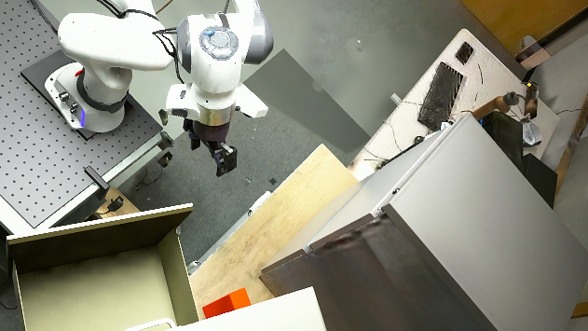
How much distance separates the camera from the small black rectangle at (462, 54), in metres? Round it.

About 2.7 m.

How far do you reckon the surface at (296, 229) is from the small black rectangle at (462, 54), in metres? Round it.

Around 1.6 m.

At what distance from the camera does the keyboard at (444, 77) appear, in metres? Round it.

The keyboard at (444, 77) sits about 2.6 m away.

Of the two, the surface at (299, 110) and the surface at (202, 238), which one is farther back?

The surface at (299, 110) is farther.

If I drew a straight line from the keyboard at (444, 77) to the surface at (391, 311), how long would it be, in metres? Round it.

It's about 1.7 m.

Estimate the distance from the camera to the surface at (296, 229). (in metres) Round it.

It's about 1.7 m away.

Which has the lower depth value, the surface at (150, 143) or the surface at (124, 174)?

The surface at (150, 143) is closer to the camera.

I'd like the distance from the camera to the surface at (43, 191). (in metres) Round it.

The camera is 1.3 m from the surface at (43, 191).

